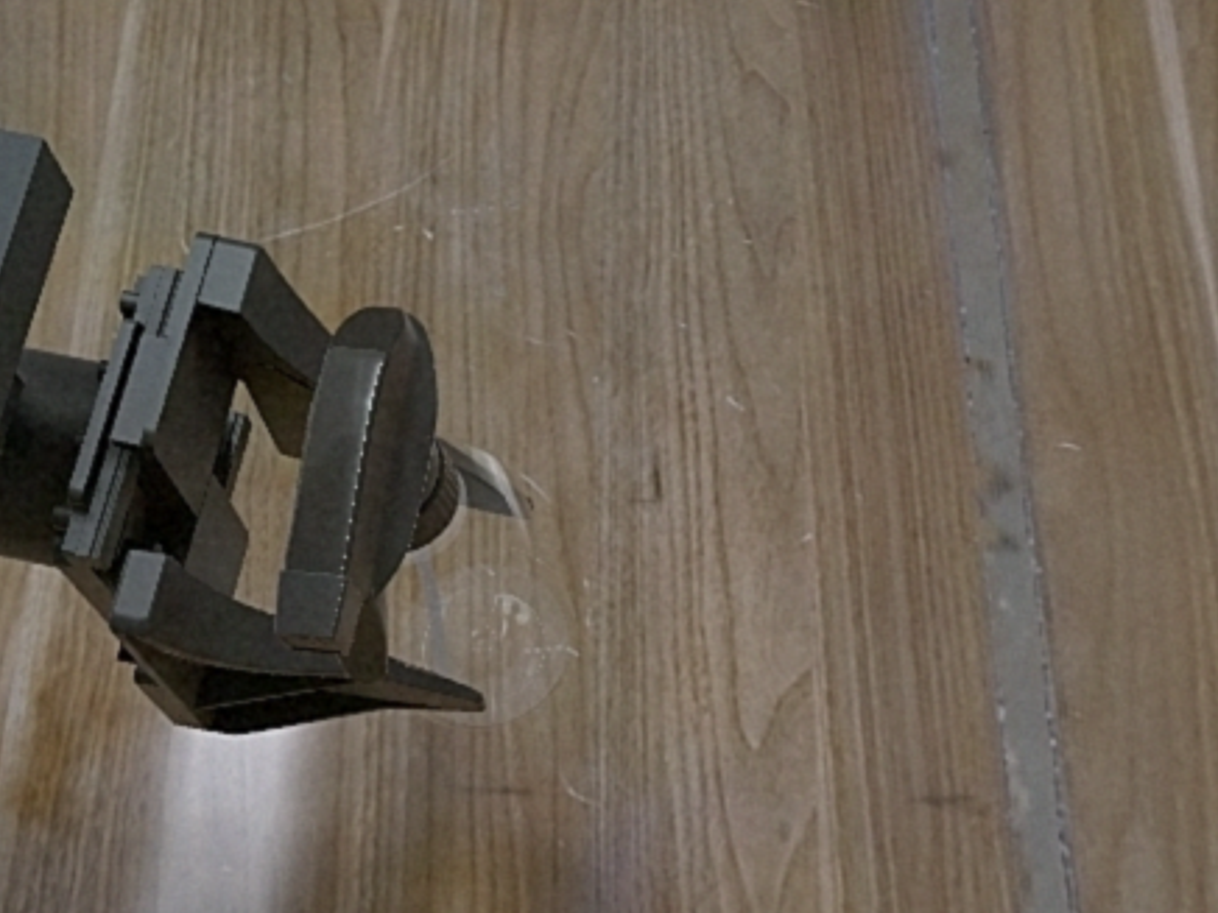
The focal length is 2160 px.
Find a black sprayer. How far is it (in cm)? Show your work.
Position in the image: (358, 464)
Opposite edges: (344, 672), (409, 313)
Size in the image = sqrt((409 - 344)^2 + (672 - 313)^2) = 365 px
Actual size: about 8.9 cm
Depth = focal length * actual size / size in the image = 2160 * 8.9 / 365 = 52.7 cm
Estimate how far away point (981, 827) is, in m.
0.767
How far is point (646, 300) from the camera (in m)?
0.865
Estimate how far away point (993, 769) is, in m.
0.780
